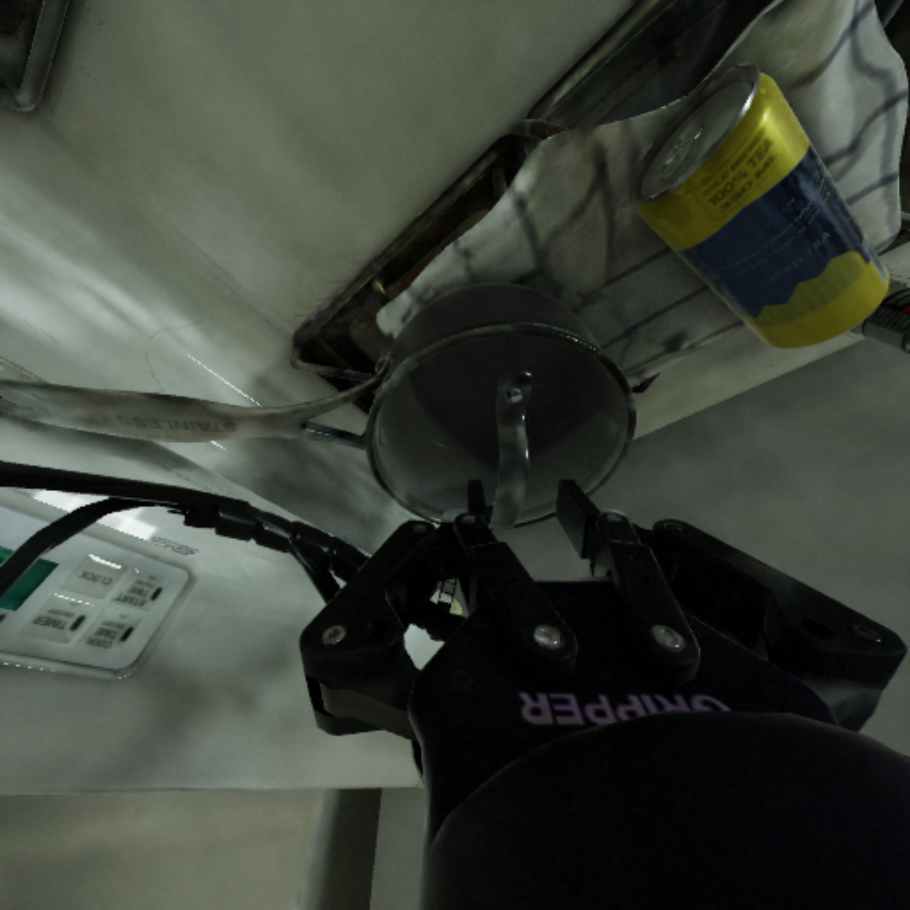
Before approaching the dark saucepan at (x=489, y=303), how far must I move horizontally and vertically to be lined up, in inches? 0.6 inches to the left, 3.8 inches up.
Is the surface at (x=726, y=432) leftward or rightward of the gripper? Right.
Which way to the surface at (x=235, y=390) from the tool tip, left or right? Left.
how much further forward from fingertips to the dark saucepan at (x=489, y=303)
[inches] 1.5 inches.
